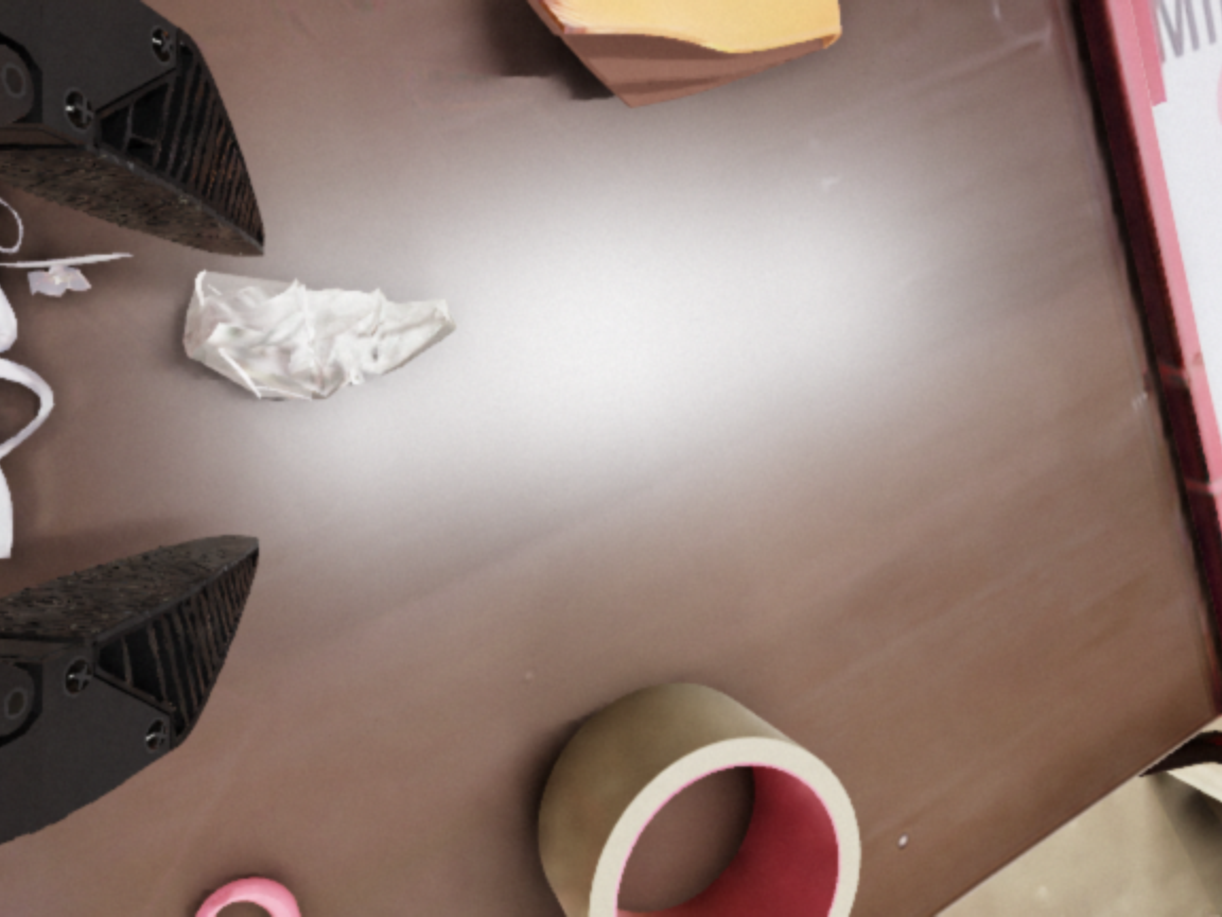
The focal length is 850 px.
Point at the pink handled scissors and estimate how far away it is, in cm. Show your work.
Position in the image: (253, 888)
Endpoints: (210, 897), (292, 897)
Apparent size = 292 - 210 = 82 px
Physical size: about 2.3 cm
Depth = focal length * physical size / apparent size = 850 * 2.3 / 82 = 23.8 cm
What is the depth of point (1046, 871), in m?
1.427
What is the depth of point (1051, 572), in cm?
35.4
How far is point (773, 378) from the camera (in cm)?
30.3
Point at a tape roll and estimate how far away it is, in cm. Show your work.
Position in the image: (798, 850)
Endpoints: (543, 800), (848, 800)
Apparent size = 848 - 543 = 305 px
Physical size: about 9.7 cm
Depth = focal length * physical size / apparent size = 850 * 9.7 / 305 = 27.0 cm
